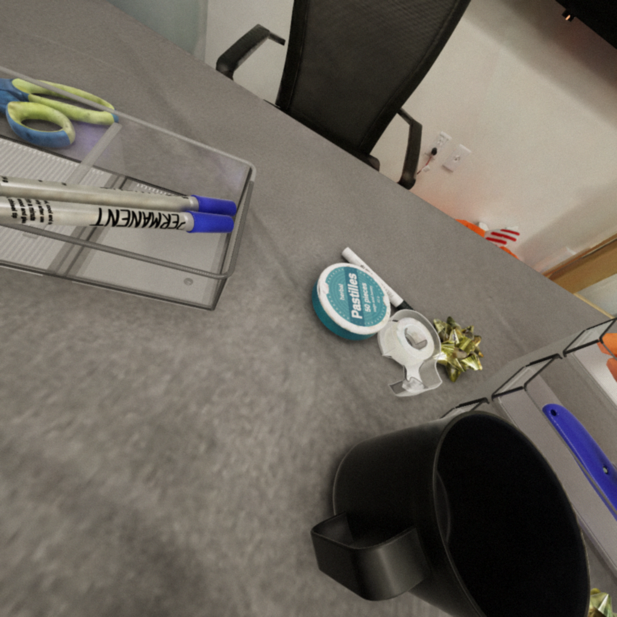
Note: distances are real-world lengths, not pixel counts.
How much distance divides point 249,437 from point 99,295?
146 mm

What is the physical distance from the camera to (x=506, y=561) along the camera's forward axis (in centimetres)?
14.3

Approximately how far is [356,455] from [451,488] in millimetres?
69

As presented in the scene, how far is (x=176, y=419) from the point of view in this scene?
18.1cm

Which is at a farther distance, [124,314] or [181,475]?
[124,314]

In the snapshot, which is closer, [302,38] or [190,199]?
[190,199]

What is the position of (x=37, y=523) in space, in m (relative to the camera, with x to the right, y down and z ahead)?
(-0.133, 0.105, 0.138)

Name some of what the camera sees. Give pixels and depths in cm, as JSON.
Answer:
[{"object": "gold bow", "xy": [452, 346], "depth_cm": 27.3}, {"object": "small tape roll", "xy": [408, 321], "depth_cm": 27.5}, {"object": "blue-capped marker", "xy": [126, 216], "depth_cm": 18.4}, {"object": "black mug", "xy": [509, 530], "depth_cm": 15.1}]

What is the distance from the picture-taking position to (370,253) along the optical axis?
1.116 feet

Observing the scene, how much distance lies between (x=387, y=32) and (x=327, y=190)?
31.98 inches

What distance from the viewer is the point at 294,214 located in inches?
12.72

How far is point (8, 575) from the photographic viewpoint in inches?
5.01

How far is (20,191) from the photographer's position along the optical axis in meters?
0.149

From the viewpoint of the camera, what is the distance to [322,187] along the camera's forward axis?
36.9 centimetres

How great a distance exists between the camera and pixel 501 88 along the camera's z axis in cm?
118.9

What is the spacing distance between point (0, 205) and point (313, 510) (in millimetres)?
243

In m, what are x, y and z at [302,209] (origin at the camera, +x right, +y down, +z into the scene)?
(-0.007, -0.116, 0.332)

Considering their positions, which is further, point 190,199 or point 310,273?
point 310,273
